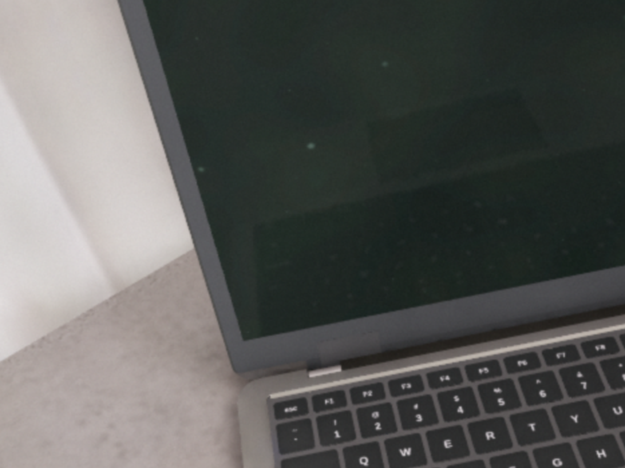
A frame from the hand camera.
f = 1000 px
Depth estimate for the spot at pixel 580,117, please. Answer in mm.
~386 mm.
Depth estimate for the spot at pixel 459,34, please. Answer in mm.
~357 mm.
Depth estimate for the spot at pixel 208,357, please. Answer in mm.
~482 mm.
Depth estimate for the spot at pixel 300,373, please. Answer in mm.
~450 mm.
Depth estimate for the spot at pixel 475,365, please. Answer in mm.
~440 mm.
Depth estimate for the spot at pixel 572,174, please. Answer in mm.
~403 mm.
